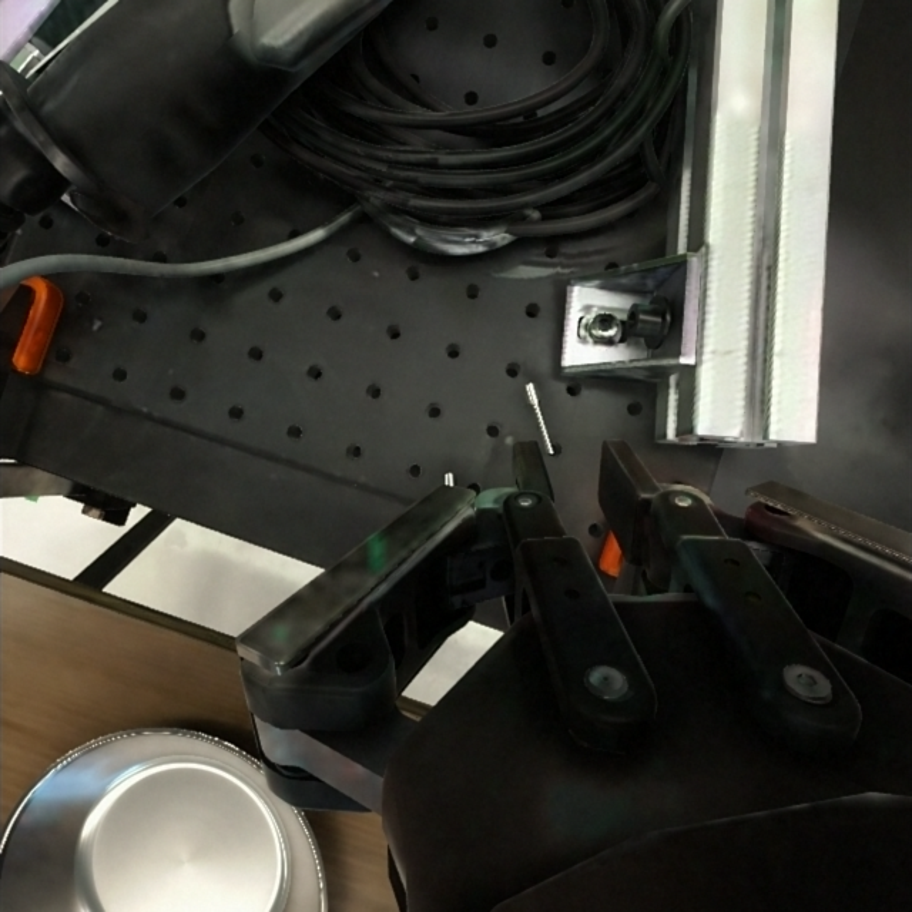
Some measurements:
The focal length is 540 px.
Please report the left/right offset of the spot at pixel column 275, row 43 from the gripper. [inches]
Left: 3.6 inches.
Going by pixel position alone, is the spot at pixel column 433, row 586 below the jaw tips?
Yes.
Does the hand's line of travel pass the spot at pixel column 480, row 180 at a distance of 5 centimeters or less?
No.
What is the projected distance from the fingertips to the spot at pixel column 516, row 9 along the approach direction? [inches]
About 4.9 inches.
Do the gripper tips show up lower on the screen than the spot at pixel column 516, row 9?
Yes.
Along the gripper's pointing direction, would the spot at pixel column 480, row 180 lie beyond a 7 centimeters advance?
No.
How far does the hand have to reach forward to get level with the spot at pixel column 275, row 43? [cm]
About 4.6 centimeters.
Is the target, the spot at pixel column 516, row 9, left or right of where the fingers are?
Left.
